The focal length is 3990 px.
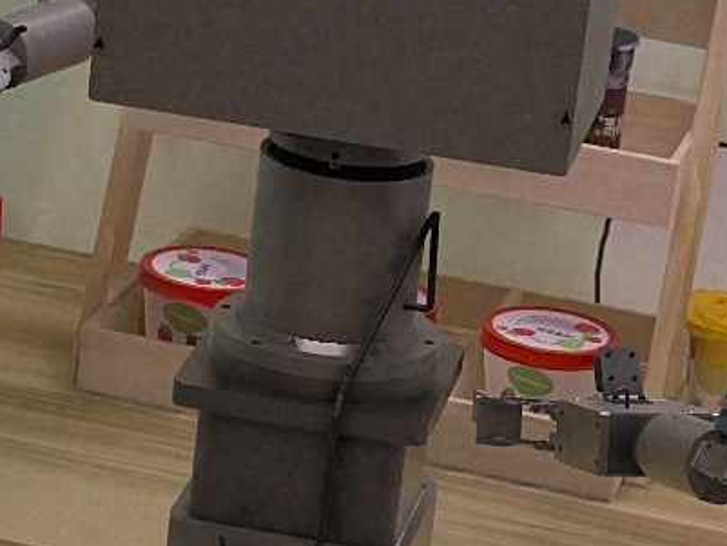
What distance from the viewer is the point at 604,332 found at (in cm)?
284.1

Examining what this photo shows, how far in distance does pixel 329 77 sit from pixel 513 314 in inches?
27.31

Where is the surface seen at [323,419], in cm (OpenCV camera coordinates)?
(-2.3, 8.3, 226.4)

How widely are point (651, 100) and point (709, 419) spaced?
44.8 centimetres

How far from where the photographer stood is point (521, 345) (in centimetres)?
279.5

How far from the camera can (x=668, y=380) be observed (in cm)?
282.2

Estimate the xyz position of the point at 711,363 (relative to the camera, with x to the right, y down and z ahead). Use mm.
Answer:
(249, 65, 2852)

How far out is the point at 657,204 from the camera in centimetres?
278.5

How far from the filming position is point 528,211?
3.067m

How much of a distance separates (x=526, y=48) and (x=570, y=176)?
25.09 inches

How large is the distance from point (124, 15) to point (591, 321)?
746 millimetres

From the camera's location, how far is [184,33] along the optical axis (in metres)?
2.196

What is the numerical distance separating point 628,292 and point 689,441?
0.667 m

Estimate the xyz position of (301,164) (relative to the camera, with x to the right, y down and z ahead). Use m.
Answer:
(-0.036, -0.063, 2.331)

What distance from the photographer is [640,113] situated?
290.0 cm

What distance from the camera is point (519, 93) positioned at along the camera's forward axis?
2.172 m

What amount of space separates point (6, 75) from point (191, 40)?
1.284 ft

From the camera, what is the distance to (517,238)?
307.2 cm
